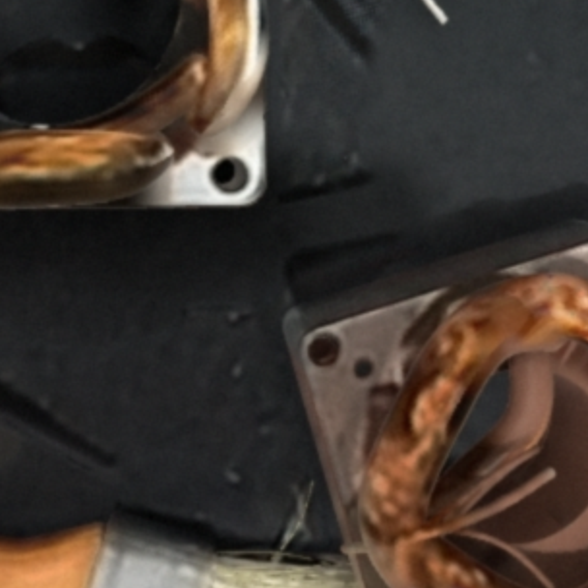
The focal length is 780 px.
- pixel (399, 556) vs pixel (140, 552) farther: pixel (140, 552)
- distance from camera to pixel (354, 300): 17.0 centimetres
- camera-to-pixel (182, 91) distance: 13.1 centimetres
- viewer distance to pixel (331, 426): 16.0 centimetres
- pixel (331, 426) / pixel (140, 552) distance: 5.7 centimetres
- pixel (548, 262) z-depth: 16.0 centimetres
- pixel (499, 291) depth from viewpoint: 14.9 centimetres
